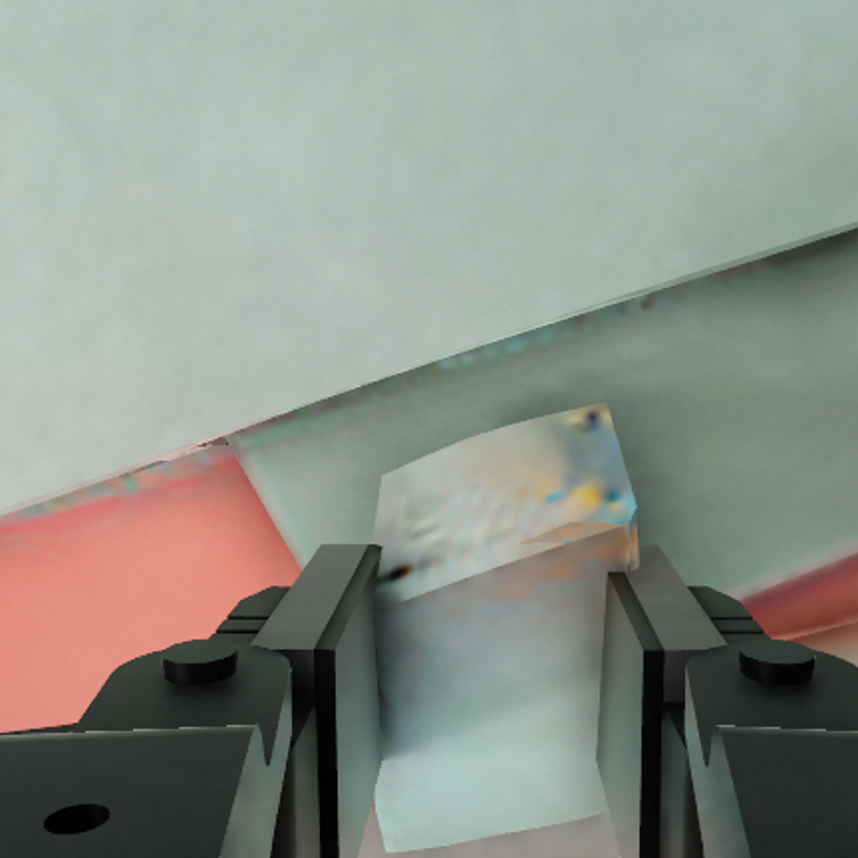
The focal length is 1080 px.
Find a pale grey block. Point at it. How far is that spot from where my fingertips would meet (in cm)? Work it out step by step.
Where the fingertips would meet: pixel (488, 655), depth ≈ 11.1 cm
Pale grey block: pixel (503, 725), depth ≈ 11.0 cm
Ahead = object depth − fingertip depth = 11.0 − 11.1 = -0.1 cm
Right of the fingertips ≈ 0.2 cm
Down from the fingertips ≈ 0.7 cm
Straight-line distance = √(ahead² + right² + down²) = √((-0.1)² + 0.2² + 0.7²) = 0.7 cm
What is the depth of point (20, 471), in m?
0.133
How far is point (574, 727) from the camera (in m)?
0.110
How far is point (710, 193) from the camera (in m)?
0.118
